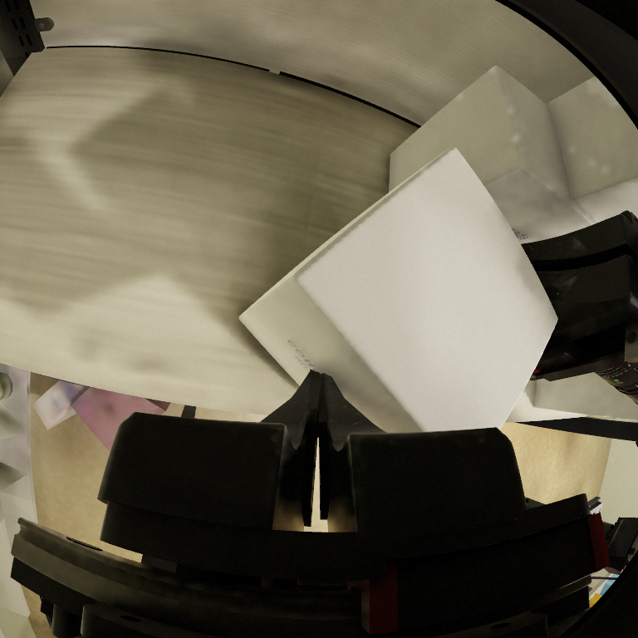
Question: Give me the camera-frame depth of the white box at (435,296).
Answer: roughly 10.0 cm

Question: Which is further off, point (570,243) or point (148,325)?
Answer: point (148,325)

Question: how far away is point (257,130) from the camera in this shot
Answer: roughly 23.8 cm

